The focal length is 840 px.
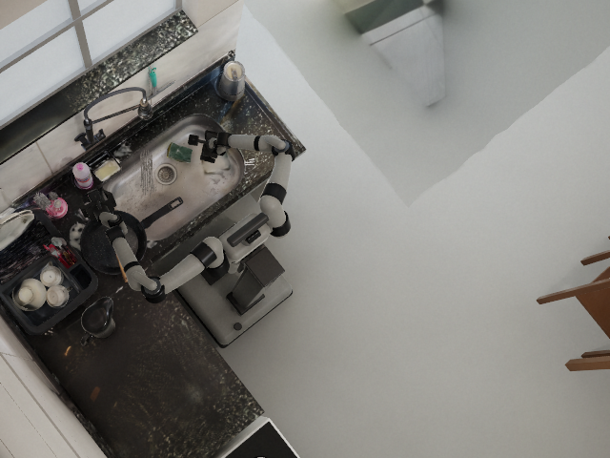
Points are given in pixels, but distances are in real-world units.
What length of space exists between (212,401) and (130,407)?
33.6cm

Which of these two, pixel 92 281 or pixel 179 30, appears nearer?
pixel 179 30

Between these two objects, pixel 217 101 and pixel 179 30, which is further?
pixel 217 101

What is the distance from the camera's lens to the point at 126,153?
143.64 inches

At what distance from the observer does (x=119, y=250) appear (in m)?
3.158

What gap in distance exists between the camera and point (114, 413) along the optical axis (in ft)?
11.268

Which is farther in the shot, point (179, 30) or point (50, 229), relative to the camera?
point (50, 229)

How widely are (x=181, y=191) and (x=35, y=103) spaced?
3.180 feet

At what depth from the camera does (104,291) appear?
138.64 inches

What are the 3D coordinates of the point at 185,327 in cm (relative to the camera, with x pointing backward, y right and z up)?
(-354.5, -50.5, -41.7)

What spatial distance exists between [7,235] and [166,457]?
1120mm

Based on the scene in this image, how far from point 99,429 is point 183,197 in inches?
42.36

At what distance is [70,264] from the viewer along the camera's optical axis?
11.423 feet

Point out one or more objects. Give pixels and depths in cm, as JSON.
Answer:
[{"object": "black dish drying rack", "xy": [90, 283], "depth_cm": 351.0}, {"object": "black sink caddy", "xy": [107, 156], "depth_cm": 362.3}, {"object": "stainless steel canister", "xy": [231, 88], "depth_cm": 362.1}, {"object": "dish soap bottle", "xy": [83, 177], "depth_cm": 337.7}]

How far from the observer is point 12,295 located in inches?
134.01

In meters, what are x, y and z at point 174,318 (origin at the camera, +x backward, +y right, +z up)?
(-3.546, -0.549, -0.376)

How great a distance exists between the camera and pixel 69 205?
3567mm

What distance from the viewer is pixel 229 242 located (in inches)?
122.19
